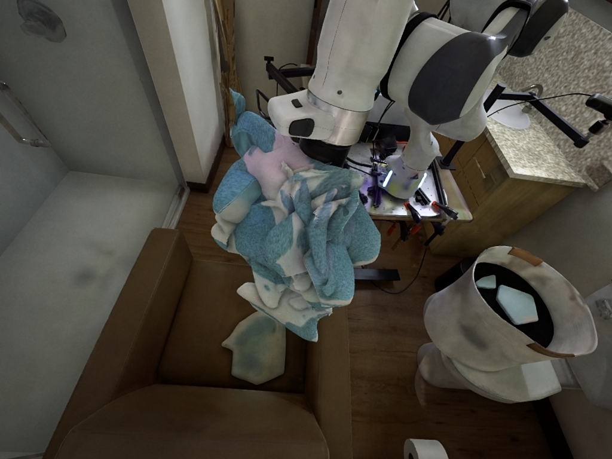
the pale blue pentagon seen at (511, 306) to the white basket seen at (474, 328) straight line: 21 cm
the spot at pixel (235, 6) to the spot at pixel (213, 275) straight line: 167 cm
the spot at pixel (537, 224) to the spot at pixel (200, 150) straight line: 216 cm
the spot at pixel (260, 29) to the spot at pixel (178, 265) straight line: 164 cm
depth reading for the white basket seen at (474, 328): 101 cm
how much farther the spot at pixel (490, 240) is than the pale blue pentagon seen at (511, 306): 76 cm
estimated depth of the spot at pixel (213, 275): 118 cm
